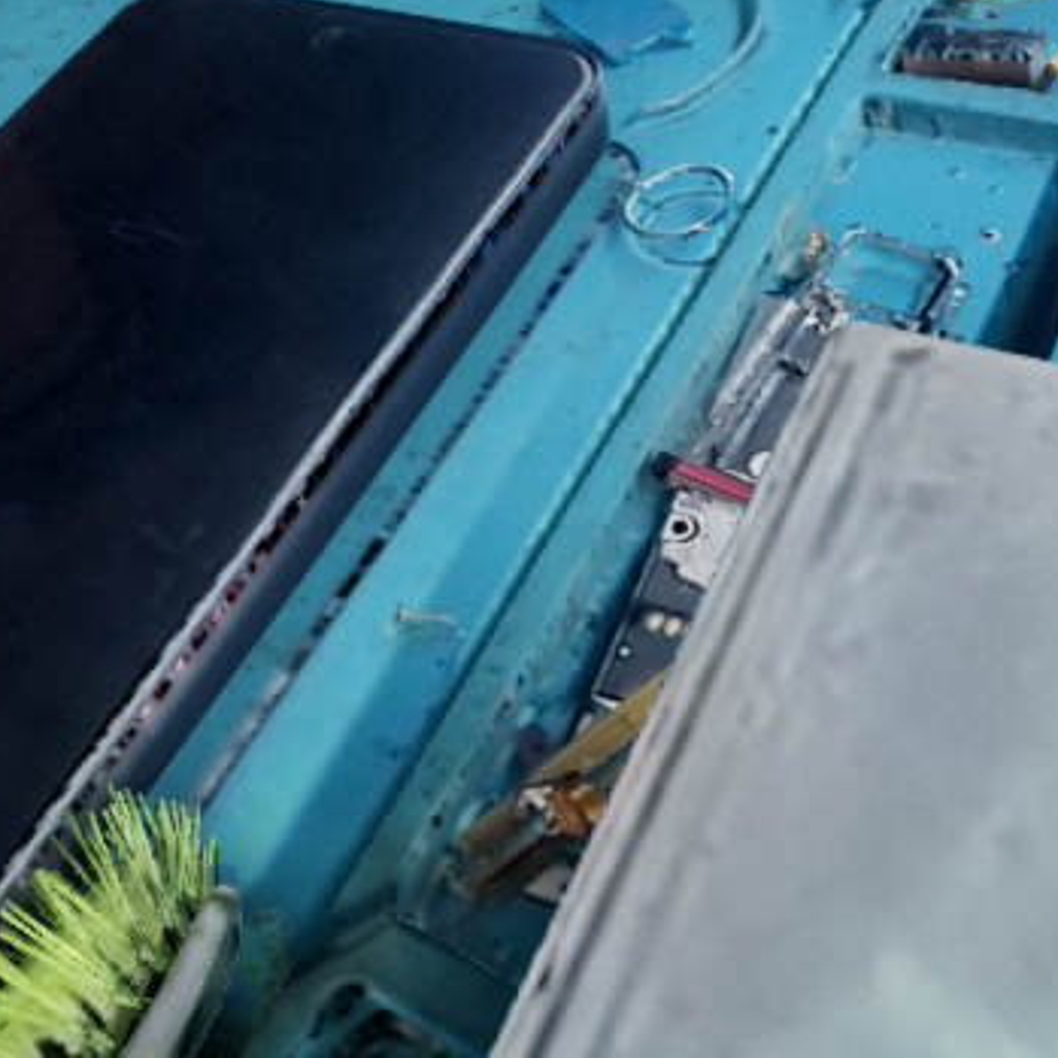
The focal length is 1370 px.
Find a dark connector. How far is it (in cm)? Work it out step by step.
Location: (1023, 53)
Edge pixels: (909, 38), (1045, 58)
Span in the image = √((1045 − 909)² + (58 − 38)²) = 137 px
True span ≈ 1.5 cm
Depth = focal length × true span ÷ span in the image = 1370 × 1.5 ÷ 137 = 15.0 cm
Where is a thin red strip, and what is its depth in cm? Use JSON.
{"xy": [713, 483], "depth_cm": 12.6}
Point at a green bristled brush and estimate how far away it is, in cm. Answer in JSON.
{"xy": [128, 904], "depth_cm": 10.4}
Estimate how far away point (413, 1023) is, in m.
0.10
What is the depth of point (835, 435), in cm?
6.6
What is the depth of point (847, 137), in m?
0.16
